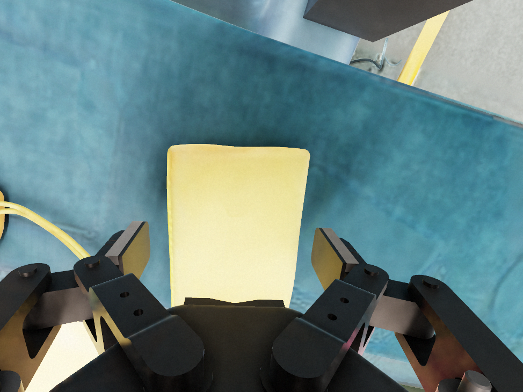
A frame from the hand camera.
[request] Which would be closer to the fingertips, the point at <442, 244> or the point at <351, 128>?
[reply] The point at <351, 128>
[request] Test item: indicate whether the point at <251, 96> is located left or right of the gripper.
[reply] Right
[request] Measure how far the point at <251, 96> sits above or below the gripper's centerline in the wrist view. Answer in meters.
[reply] Up by 0.071 m
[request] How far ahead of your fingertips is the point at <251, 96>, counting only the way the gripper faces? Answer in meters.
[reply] 0.025 m
